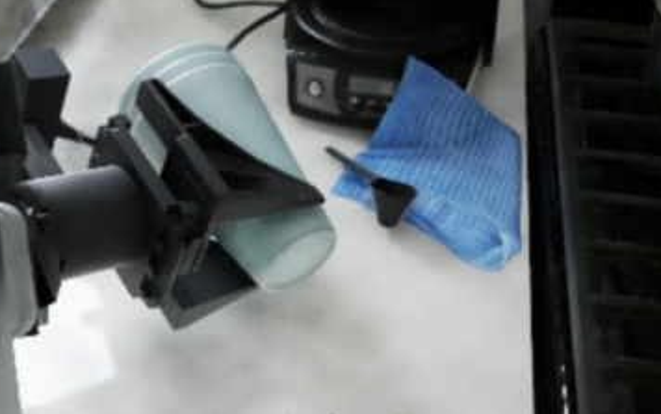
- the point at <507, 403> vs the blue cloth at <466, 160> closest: the point at <507, 403>
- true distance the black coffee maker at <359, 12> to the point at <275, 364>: 35.2 centimeters
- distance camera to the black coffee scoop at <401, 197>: 67.7 centimeters
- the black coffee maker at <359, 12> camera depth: 83.4 centimeters
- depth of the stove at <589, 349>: 57.6 centimeters
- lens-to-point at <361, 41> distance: 79.8 centimeters
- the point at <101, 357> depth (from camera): 60.7 centimeters
